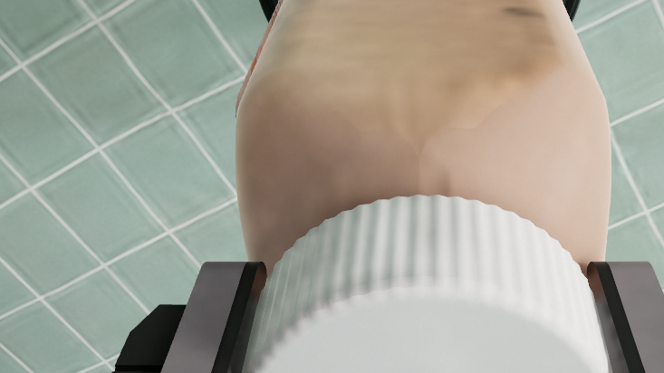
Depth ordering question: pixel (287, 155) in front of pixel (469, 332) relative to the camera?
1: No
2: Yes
1
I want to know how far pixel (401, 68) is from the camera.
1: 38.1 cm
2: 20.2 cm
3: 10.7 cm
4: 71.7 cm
3
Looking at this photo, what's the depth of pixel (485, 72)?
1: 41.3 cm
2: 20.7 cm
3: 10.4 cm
3
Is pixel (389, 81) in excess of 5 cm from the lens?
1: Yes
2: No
1
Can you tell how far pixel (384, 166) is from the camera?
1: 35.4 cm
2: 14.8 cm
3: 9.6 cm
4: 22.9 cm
3
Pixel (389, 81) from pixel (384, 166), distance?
1.4 cm
